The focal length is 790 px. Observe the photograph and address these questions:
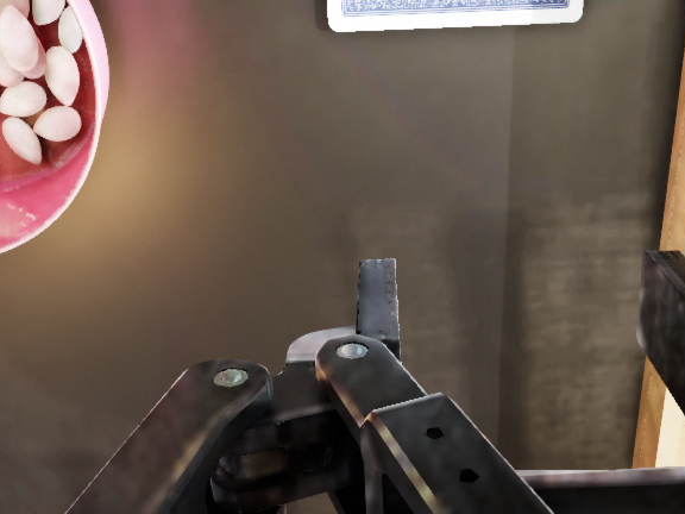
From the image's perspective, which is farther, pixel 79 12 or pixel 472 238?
pixel 472 238

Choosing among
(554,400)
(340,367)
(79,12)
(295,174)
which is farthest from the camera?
(554,400)

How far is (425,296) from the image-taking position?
0.318 m

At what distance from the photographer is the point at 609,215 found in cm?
30.1

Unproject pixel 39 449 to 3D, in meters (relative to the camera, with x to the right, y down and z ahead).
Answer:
(-0.133, 0.084, 0.354)

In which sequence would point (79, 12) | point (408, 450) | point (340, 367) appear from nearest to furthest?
point (408, 450), point (340, 367), point (79, 12)

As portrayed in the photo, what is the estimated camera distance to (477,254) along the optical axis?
0.309 metres

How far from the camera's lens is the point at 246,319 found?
32.5 cm

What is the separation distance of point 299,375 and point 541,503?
0.178ft

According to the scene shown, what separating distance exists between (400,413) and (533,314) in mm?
230

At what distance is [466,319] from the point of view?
1.053ft

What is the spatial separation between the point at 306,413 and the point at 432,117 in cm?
18.9

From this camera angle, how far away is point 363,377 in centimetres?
11.6

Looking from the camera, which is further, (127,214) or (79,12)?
(127,214)

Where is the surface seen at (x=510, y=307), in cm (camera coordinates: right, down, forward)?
(6.8, 2.0, 31.8)

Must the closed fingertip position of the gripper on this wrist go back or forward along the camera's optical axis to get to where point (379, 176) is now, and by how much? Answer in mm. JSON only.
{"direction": "forward", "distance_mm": 128}

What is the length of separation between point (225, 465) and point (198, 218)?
0.196 metres

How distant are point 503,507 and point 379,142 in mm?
222

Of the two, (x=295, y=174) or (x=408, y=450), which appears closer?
(x=408, y=450)

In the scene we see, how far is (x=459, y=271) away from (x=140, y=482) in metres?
0.228

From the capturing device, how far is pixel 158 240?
31.3 cm

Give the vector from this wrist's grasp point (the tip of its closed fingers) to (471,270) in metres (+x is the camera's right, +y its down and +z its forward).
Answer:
(0.014, -0.002, 0.141)

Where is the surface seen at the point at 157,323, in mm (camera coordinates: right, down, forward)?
(-75, 27, 327)

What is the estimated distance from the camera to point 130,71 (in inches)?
11.32

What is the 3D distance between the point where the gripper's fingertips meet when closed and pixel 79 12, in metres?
0.151

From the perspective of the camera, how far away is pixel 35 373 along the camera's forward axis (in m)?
0.339

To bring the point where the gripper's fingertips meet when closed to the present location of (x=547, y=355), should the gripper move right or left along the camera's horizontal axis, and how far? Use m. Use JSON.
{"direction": "right", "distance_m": 0.048}
